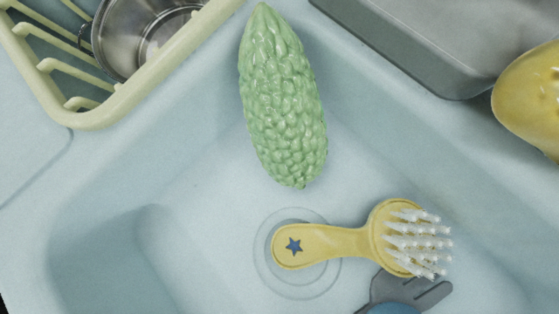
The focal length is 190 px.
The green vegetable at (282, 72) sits 3.2 inches from the camera.
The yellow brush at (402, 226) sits 3.6 inches from the camera.
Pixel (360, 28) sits 2.9 inches from the camera.
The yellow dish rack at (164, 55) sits 3.3 inches from the camera.
